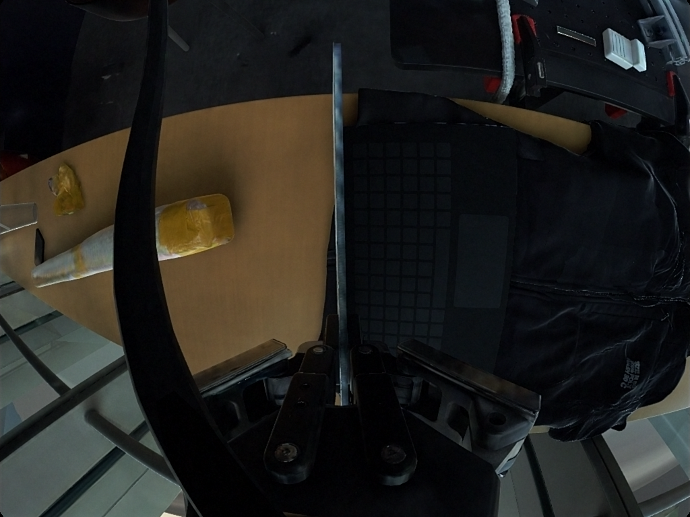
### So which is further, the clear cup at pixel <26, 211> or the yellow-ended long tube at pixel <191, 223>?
The clear cup

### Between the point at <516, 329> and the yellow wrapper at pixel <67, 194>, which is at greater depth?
The yellow wrapper at pixel <67, 194>

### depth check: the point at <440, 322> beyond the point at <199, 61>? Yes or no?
No

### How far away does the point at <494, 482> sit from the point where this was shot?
5.2 centimetres

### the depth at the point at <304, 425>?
6.9 centimetres

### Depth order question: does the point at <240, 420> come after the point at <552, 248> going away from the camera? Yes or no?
No

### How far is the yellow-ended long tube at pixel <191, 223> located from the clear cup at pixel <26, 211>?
78.2 centimetres

